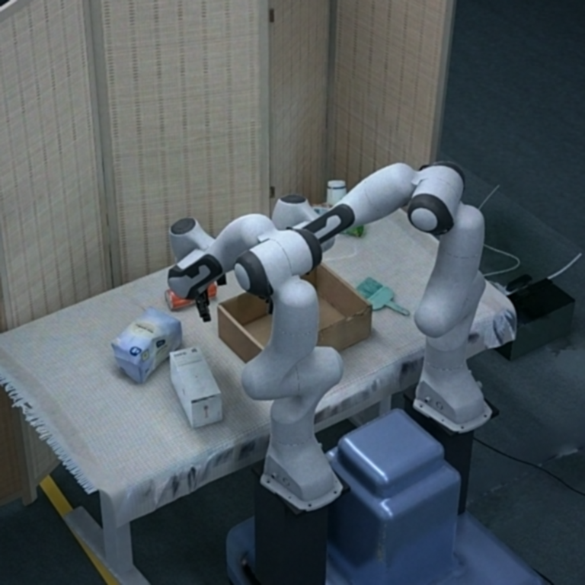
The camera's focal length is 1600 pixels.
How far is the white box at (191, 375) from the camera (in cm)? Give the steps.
True span: about 22.4 cm
Endpoints: (180, 350), (212, 422)
Apparent span = sqrt((212 - 180)^2 + (422 - 350)^2) = 79 px
Depth = focal length * true span / apparent span = 1600 * 22.4 / 79 = 453.7 cm
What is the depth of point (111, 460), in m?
4.179
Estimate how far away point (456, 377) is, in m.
4.260
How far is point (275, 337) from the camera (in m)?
3.805
